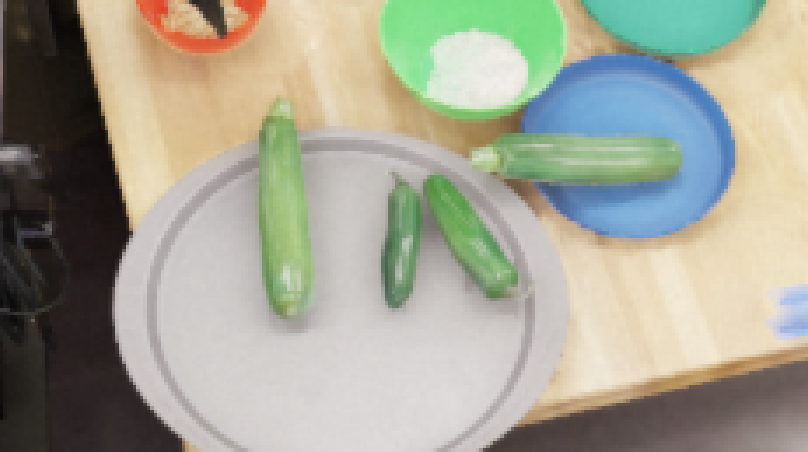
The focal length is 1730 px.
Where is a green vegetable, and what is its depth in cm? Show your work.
Location: (599, 152)
Opposite edges: (472, 159), (681, 159)
Size in pixels = 681 − 472 = 209 px
Real size ≈ 17.9 cm
Depth = focal length × real size ÷ size in pixels = 1730 × 17.9 ÷ 209 = 148.2 cm
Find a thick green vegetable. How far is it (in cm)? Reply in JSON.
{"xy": [463, 243], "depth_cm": 140.2}
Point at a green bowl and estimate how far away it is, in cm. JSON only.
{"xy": [505, 5], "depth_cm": 150.8}
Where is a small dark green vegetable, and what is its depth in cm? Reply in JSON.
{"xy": [404, 211], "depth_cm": 140.7}
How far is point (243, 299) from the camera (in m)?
1.386
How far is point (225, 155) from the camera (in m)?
1.426
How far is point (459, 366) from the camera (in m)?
1.389
